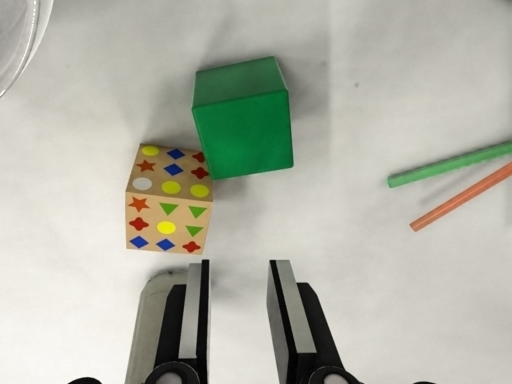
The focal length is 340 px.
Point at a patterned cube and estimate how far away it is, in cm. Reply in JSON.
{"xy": [178, 186], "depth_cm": 21.5}
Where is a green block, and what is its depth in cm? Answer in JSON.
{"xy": [261, 137], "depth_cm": 18.4}
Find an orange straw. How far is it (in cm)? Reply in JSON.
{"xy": [464, 197], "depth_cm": 24.7}
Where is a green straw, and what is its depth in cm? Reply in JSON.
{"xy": [419, 174], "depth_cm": 25.8}
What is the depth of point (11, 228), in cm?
30.0
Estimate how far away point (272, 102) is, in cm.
17.1
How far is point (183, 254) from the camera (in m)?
0.33
